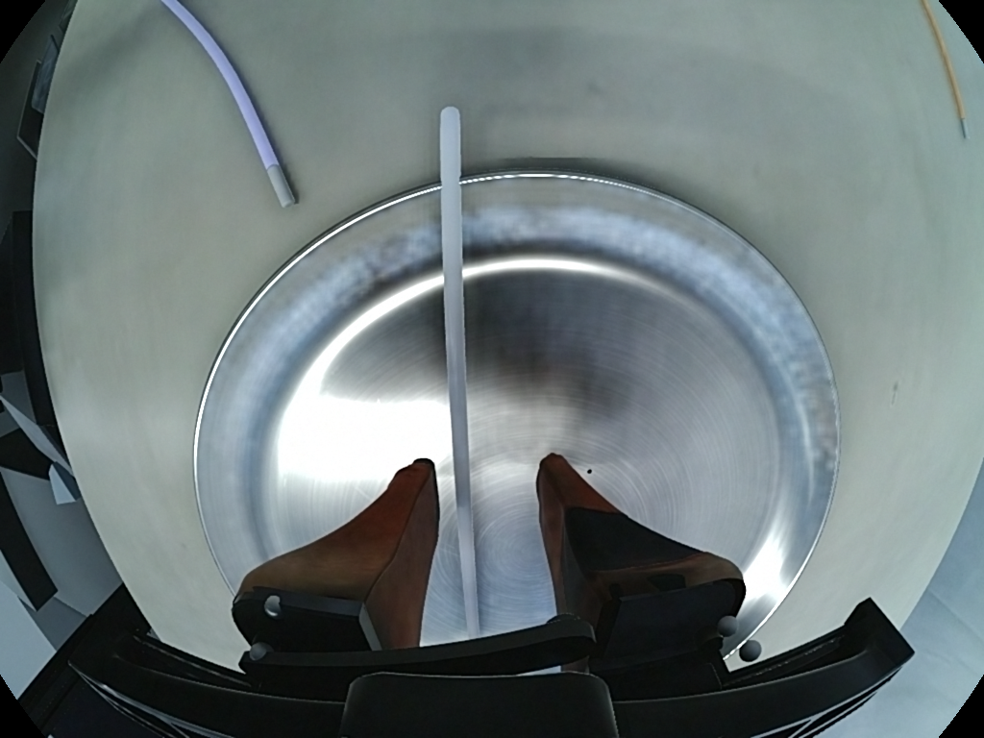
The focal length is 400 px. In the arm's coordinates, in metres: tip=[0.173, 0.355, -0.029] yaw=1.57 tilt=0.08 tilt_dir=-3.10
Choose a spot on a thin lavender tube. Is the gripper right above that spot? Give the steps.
Thin lavender tube: pixel (230, 73)
Where the gripper would land: (487, 460)
Gap right in the picture ≈ -0.090 m
Gap up in the picture ≈ 0.145 m
Picture right, in the arm's axes = (cos(yaw), sin(yaw)) = (cos(1.57), sin(1.57)) = (0.001, 1.000)
Picture up, in the arm's axes = (-sin(yaw), cos(yaw)) = (-1.000, 0.001)
Move = gap right * picture right + gap up * picture up = -0.090 * (0.001, 1.000) + 0.145 * (-1.000, 0.001) = (-0.145, -0.090) m
New position = tip + move = (0.173, 0.355) + (-0.145, -0.090) = (0.028, 0.265) m
Distance to move = sqrt((-0.145)^2 + (-0.090)^2) = 0.171 m
Lined up (within 0.02 m)? 0.171 >= 0.02, so no
